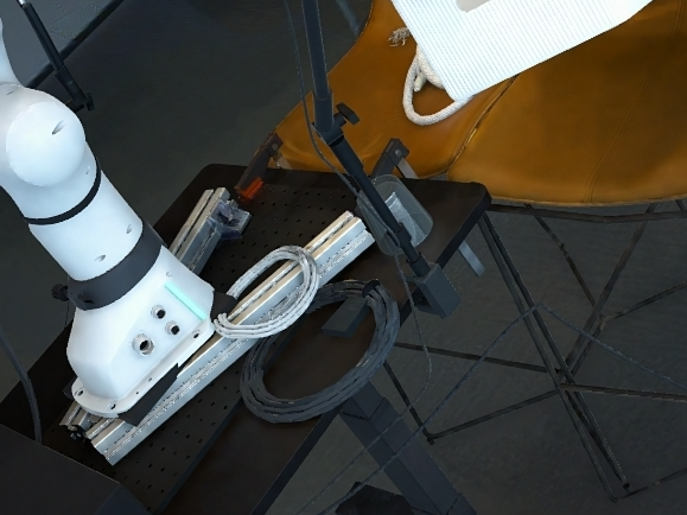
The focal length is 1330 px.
1. I'd like the distance from the camera to the tan chair near 649,124. Use m.
1.80
2. which one closer to camera, the braided white rope near 431,118 or the point at 288,444?
point at 288,444
3. Now find how far the grey cable coil near 305,264 is from the point at 241,281. Use m.
0.11
4. Between the tan chair near 649,124 and the braided white rope near 431,118, what's the distance in m?
0.37
